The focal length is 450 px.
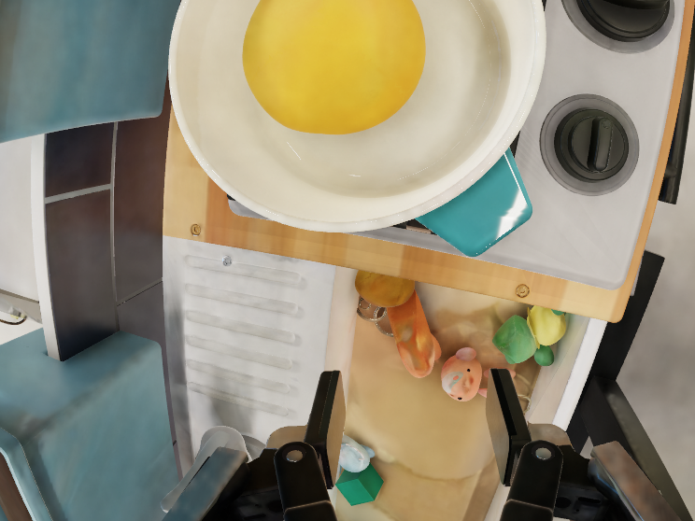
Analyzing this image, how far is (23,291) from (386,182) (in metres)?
1.390

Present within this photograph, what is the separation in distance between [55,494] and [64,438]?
0.024 m

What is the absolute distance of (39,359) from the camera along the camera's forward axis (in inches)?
7.39

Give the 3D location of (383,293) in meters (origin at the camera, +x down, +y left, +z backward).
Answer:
(0.023, -0.024, -0.303)

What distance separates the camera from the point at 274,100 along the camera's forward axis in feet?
0.463

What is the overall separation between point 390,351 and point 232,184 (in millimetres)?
246

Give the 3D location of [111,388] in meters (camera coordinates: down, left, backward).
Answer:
(0.055, 0.113, -0.186)

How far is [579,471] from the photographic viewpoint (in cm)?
9.8

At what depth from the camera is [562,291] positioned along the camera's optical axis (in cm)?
22.0

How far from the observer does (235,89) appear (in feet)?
0.591

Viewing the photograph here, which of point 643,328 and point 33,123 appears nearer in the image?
point 33,123

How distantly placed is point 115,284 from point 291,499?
0.603 ft

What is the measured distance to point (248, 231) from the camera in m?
0.256

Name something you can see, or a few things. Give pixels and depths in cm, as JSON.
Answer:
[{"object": "green block", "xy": [355, 493], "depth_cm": 37.7}, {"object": "yellow rounded toy", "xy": [302, 36], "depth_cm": 12.3}]

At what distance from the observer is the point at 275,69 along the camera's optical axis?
13.2 centimetres

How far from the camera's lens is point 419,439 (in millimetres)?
372

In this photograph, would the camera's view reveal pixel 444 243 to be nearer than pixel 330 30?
No
